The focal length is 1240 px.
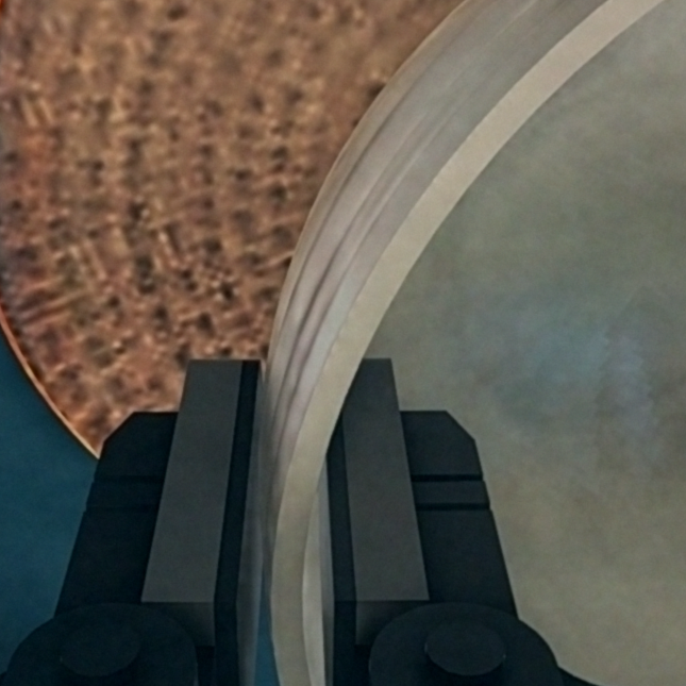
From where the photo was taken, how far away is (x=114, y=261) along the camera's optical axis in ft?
0.569

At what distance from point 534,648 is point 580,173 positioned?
8.2cm

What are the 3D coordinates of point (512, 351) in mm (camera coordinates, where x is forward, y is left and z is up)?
(160, -22, -1)

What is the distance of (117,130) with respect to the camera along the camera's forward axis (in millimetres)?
164

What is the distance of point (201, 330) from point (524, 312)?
0.164 ft

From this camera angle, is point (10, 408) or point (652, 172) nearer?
point (652, 172)

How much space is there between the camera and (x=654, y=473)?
17.3cm

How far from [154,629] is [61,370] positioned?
10.2 cm

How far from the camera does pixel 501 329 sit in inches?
6.22

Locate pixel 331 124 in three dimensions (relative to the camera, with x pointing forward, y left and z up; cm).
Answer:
(17.2, 0.2, 3.0)

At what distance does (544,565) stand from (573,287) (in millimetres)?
38

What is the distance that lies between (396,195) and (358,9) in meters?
0.081

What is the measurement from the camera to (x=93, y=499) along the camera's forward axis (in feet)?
0.337

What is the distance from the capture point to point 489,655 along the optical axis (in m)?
0.078

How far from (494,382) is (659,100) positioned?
0.133ft

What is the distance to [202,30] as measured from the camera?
6.33 inches

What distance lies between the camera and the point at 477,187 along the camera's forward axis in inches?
5.77

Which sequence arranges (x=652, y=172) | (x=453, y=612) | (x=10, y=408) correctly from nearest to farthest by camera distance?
(x=453, y=612) < (x=652, y=172) < (x=10, y=408)

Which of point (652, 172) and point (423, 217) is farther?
point (652, 172)

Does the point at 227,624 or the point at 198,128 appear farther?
the point at 198,128

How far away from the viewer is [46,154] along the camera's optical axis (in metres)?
0.163

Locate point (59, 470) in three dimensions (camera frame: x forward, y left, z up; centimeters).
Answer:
(19.5, 4.5, -2.0)

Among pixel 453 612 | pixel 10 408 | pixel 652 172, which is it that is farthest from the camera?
pixel 10 408
